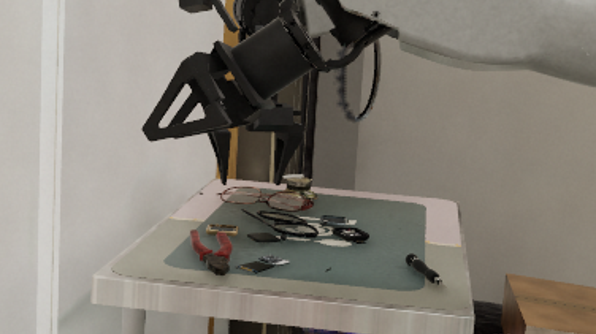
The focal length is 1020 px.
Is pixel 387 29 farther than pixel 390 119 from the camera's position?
No

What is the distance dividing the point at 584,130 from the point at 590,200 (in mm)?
193

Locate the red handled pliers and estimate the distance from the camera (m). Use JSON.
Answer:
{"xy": [205, 254], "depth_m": 1.220}

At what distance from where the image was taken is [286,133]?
128.4 cm

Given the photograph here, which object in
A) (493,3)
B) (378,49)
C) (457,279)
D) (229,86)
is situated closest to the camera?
(493,3)

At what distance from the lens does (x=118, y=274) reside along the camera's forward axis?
115.5 centimetres

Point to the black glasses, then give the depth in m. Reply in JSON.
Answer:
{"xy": [295, 223], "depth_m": 1.406}

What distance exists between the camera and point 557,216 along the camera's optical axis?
2801mm

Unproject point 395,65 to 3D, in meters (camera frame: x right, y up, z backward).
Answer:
(0.268, 0.278, -2.796)

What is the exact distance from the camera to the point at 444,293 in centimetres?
116.3

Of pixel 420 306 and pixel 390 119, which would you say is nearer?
pixel 420 306

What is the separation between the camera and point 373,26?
89.6cm

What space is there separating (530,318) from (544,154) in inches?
30.46

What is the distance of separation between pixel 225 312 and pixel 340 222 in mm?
364

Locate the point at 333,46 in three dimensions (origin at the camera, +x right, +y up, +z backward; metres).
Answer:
(0.073, 0.245, -2.075)

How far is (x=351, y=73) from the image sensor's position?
7.686 ft

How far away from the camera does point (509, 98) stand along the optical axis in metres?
2.768

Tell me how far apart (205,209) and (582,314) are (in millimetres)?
1060

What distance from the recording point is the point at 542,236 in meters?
2.816
